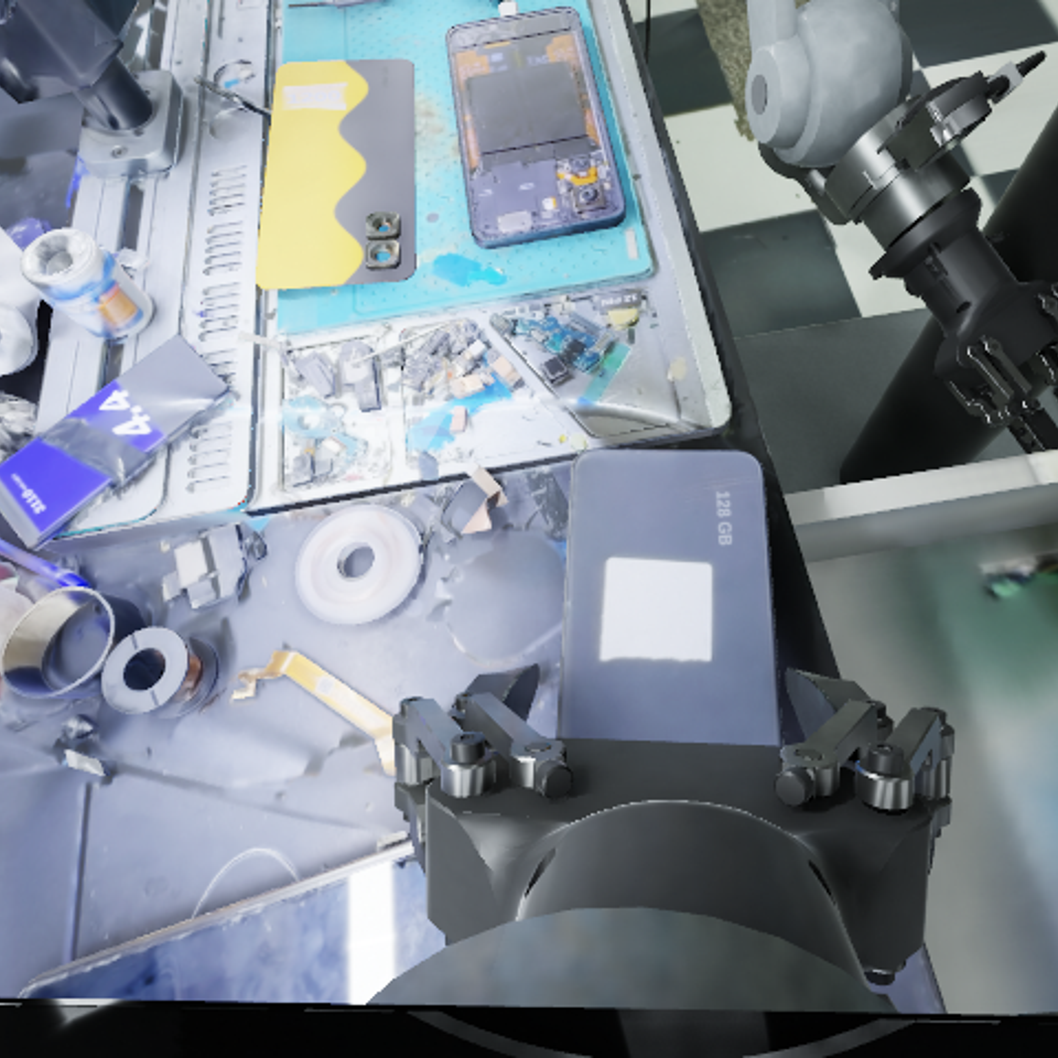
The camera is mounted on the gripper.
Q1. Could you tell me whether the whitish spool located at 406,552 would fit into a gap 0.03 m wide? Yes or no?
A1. No.

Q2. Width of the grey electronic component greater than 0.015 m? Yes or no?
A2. Yes.

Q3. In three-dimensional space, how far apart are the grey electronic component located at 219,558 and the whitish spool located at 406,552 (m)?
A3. 0.082 m.

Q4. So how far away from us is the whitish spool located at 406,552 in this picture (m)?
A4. 0.274 m.

